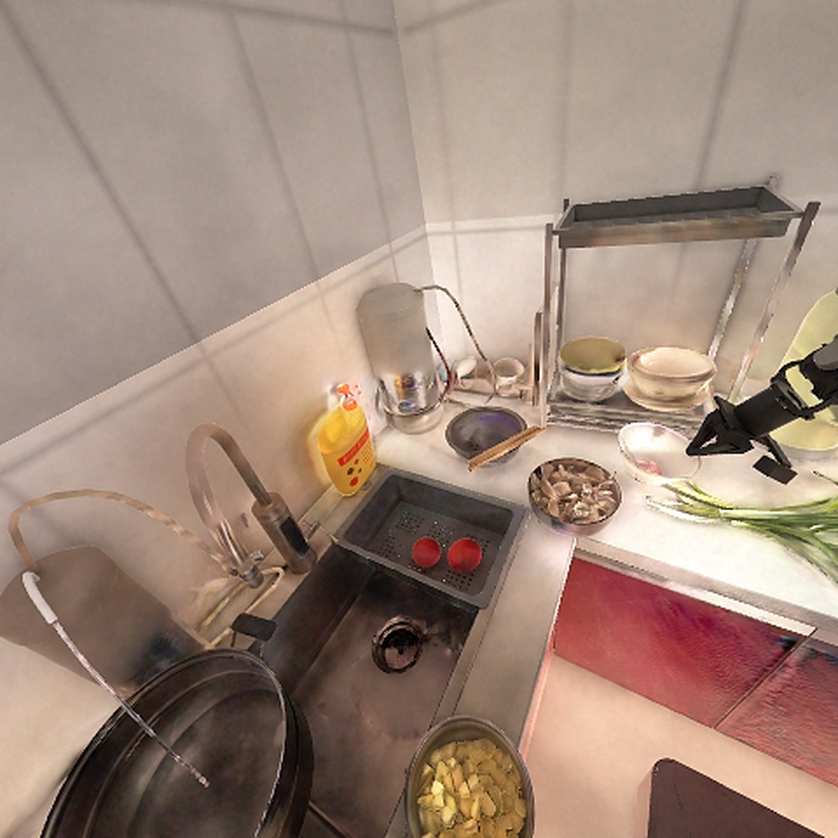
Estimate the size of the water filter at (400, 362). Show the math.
Real size: about 41.4 cm
Edge pixels: (386, 284), (412, 430)
Size in the image = sqrt((412 - 386)^2 + (430 - 284)^2) = 148 px
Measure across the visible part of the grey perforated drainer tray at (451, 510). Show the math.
Real size: about 23.7 cm
Edge pixels: (405, 582), (443, 485)
Size in the image = sqrt((443 - 405)^2 + (582 - 485)^2) = 104 px
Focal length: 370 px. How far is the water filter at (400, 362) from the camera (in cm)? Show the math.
Depth = focal length * real size / size in the image = 370 * 41.4 / 148 = 103.5 cm
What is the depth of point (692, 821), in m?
0.796
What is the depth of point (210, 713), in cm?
59.8
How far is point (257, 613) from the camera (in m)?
0.741
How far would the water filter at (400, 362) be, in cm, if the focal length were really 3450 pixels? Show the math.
Depth = focal length * real size / size in the image = 3450 * 41.4 / 148 = 965.1 cm
